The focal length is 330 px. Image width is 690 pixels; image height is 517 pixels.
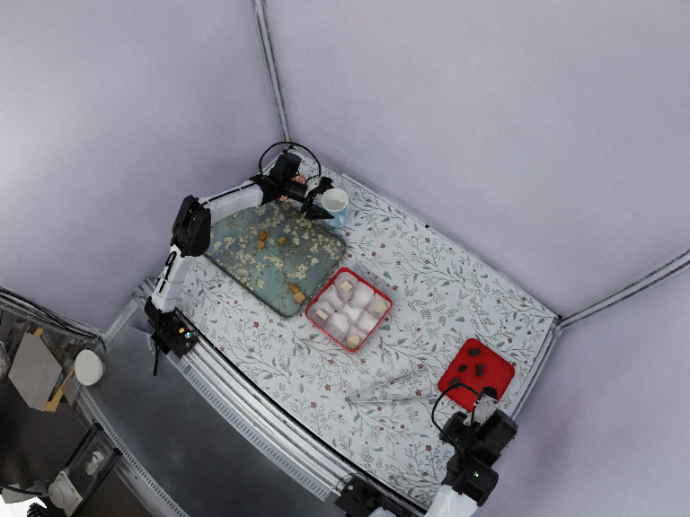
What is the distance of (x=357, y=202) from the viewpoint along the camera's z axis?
1104mm

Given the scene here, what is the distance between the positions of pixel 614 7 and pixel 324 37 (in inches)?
25.69

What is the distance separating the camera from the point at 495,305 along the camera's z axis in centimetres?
94.8

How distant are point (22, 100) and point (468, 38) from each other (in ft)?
2.904

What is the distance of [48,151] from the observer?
1.654ft

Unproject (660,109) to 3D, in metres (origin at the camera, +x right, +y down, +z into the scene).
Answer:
(0.512, -0.241, 0.326)

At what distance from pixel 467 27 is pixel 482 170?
359mm

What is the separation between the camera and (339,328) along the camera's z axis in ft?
3.069

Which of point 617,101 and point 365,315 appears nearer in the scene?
point 617,101

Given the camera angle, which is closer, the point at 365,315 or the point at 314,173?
the point at 365,315

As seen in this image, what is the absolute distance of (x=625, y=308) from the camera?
0.630m

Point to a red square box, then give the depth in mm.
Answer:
(342, 268), 960 mm

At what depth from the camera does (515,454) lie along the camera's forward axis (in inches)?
27.88

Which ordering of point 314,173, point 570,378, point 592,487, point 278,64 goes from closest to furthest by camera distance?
point 592,487
point 570,378
point 278,64
point 314,173

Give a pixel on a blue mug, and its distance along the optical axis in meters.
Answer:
(331, 201), 1.044 meters

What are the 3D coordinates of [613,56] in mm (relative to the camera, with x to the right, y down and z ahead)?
(420, -317, 331)

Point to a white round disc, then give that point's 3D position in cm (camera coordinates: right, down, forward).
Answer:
(85, 365), at (-89.7, 37.1, 86.6)

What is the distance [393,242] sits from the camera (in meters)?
1.041

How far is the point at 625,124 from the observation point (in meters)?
0.398

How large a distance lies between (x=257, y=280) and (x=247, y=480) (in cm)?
60.3
